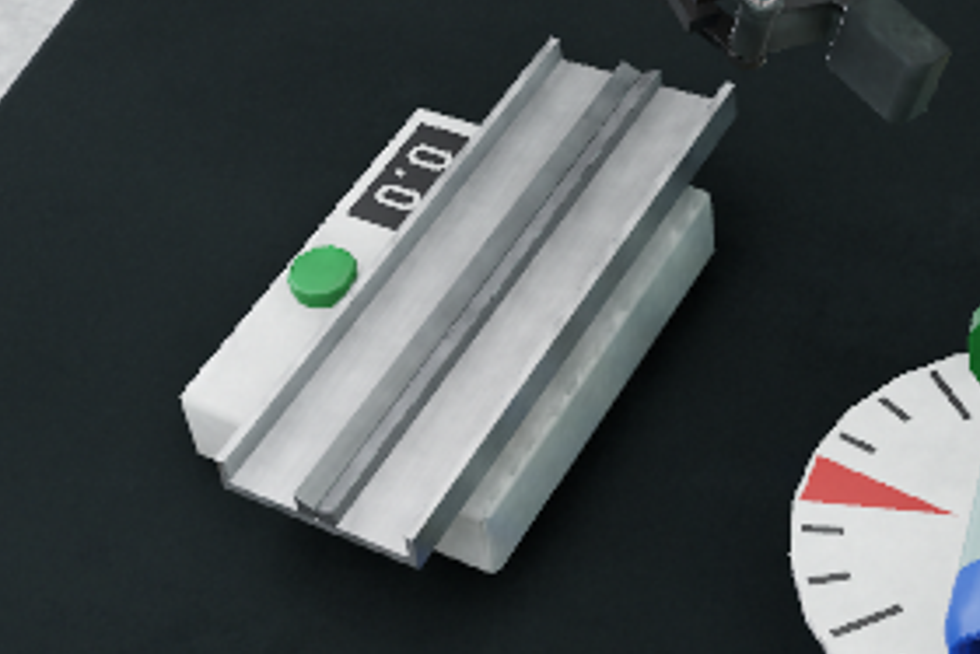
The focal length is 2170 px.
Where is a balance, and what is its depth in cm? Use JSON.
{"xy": [421, 445], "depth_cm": 55.5}
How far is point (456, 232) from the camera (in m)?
0.61
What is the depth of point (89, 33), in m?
0.78
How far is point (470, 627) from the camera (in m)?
0.56
